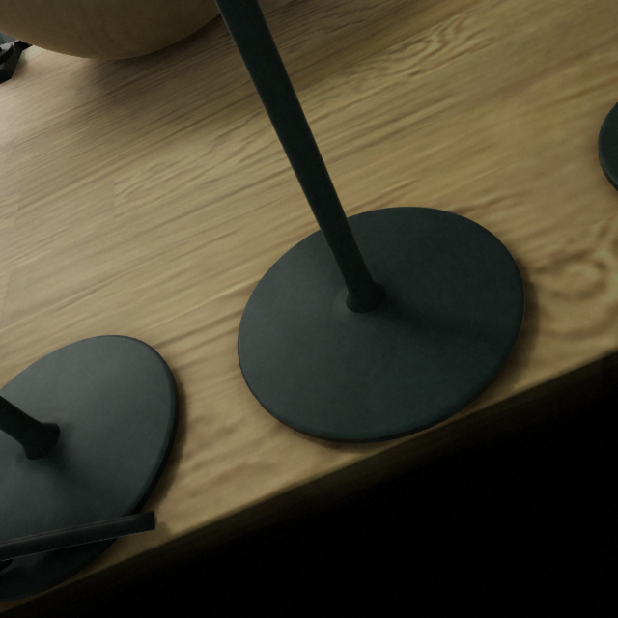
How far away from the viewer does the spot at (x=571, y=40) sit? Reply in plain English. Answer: The camera depth at the spot at (x=571, y=40) is 11.2 inches.
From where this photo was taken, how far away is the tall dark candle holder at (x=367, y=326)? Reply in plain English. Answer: The depth of the tall dark candle holder at (x=367, y=326) is 7.9 inches.
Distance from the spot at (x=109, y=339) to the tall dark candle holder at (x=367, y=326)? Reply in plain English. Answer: The estimated distance from the spot at (x=109, y=339) to the tall dark candle holder at (x=367, y=326) is 4.8 inches.
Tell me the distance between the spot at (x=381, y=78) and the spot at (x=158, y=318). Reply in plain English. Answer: The 3D distance between the spot at (x=381, y=78) and the spot at (x=158, y=318) comes to 7.6 inches.
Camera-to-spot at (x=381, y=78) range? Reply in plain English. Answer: The spot at (x=381, y=78) is at a depth of 12.8 inches.
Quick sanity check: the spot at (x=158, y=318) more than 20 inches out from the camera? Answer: no
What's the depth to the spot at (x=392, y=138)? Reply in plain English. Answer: From where the picture was taken, the spot at (x=392, y=138) is about 11.2 inches away.
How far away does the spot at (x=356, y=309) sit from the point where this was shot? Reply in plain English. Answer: From where the picture was taken, the spot at (x=356, y=309) is about 8.0 inches away.
